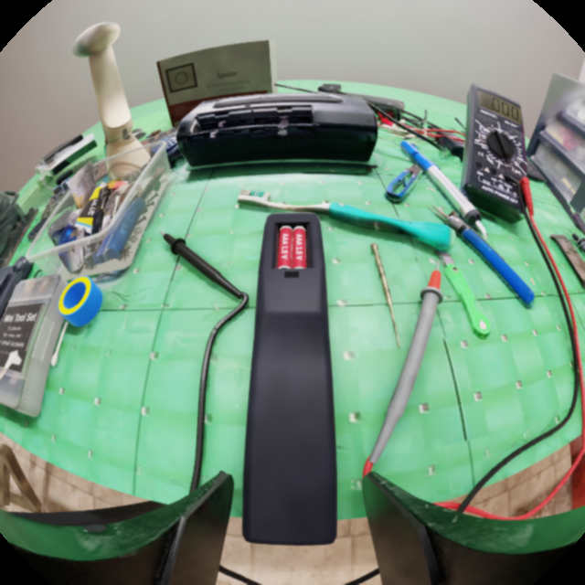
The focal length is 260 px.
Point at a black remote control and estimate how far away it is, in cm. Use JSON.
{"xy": [283, 478], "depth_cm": 10.2}
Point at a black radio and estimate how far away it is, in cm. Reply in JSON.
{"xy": [334, 123], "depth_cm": 23.7}
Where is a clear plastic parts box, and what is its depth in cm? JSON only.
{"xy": [72, 259], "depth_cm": 17.0}
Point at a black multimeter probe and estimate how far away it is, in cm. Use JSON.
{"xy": [207, 271], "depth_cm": 18.2}
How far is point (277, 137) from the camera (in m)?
0.25
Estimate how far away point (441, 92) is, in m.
0.66
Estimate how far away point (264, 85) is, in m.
0.36
